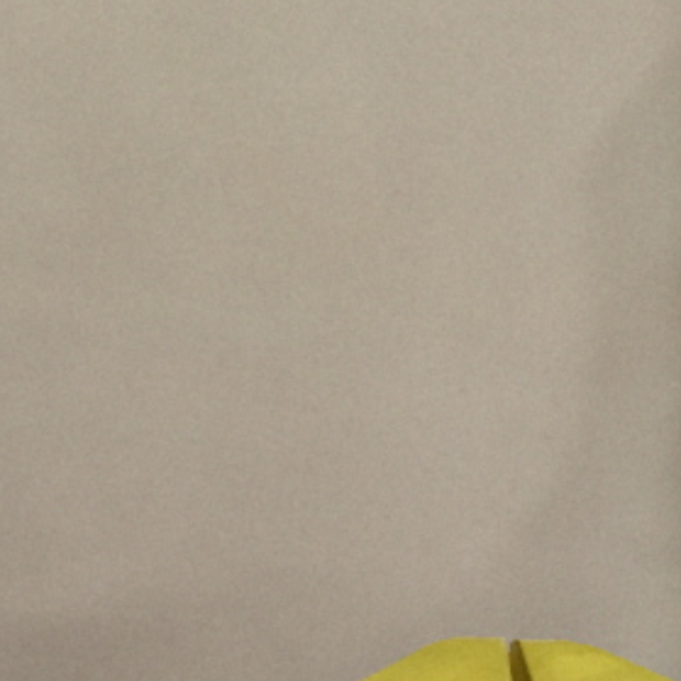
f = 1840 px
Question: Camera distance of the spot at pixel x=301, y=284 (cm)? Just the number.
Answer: 15.0

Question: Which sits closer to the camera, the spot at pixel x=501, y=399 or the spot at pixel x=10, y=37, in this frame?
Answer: spot at pixel x=10, y=37

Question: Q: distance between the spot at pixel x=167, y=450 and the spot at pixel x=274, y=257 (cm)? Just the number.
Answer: 2.0

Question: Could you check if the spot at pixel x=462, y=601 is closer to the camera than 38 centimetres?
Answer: yes

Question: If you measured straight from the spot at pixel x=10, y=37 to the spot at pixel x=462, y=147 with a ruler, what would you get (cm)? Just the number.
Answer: 3.7

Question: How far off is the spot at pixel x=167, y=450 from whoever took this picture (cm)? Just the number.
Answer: 15.7

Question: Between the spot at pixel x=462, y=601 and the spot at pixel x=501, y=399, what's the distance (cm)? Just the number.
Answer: 2.3

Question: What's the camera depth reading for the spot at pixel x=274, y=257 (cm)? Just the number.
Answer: 14.8

